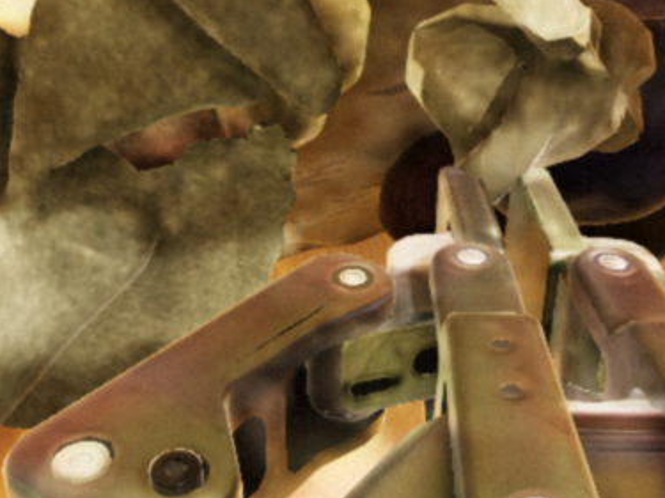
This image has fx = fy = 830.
<question>If you measured from the camera, would pixel (406, 484) or pixel (149, 149) be closer?</question>
<answer>pixel (406, 484)</answer>
<question>If you measured from the camera, would pixel (485, 71) or pixel (587, 440) be closer?</question>
<answer>pixel (587, 440)</answer>
<question>If you measured from the camera, would pixel (571, 197) or pixel (362, 344) be closer?</question>
<answer>pixel (362, 344)</answer>
<question>Camera distance of pixel (215, 284)? In meters, please.</question>
<answer>around 0.256 m</answer>
<question>How much distance lies between pixel (406, 484) and pixel (149, 149), point to point? In meters, please.</question>
<answer>around 0.178 m</answer>
<question>What is the distance between pixel (587, 440) and pixel (362, 344), measured point to point? In meters, please.</question>
<answer>around 0.037 m</answer>
